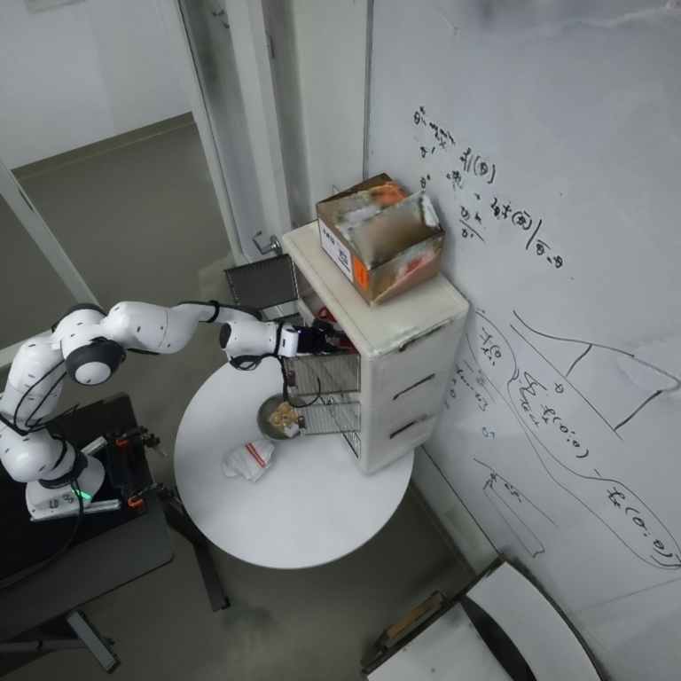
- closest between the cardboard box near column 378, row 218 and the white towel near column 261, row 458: the cardboard box
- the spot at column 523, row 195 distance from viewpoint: 0.96 metres
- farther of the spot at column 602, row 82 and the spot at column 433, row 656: the spot at column 433, row 656
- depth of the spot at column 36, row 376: 1.12 metres
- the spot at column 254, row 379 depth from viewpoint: 2.11 metres
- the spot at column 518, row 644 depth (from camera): 1.78 metres
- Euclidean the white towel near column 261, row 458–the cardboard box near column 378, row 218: 1.07 metres
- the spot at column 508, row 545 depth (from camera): 1.77 metres
